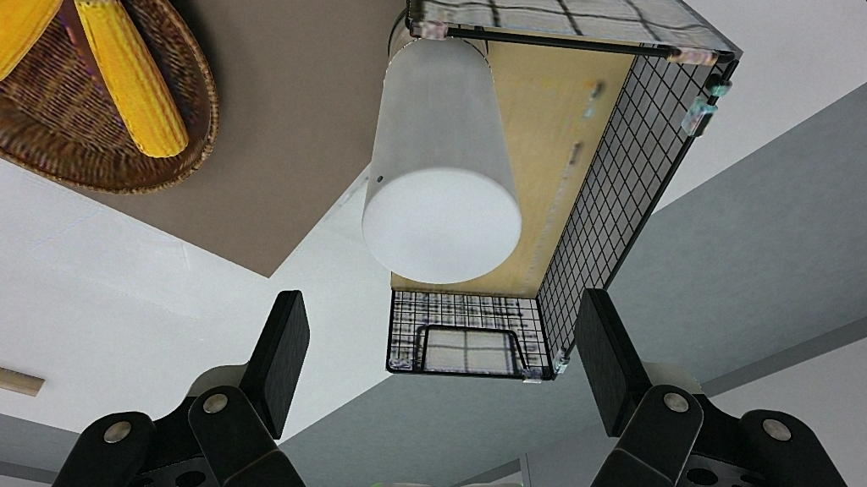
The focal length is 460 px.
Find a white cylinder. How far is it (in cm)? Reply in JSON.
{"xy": [436, 134], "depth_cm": 16.9}
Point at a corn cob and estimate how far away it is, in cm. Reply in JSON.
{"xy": [146, 123], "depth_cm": 44.9}
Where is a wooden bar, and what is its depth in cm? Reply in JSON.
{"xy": [31, 382], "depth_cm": 89.9}
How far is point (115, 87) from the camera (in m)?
0.426
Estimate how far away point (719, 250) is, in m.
1.742
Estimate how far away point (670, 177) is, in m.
0.264
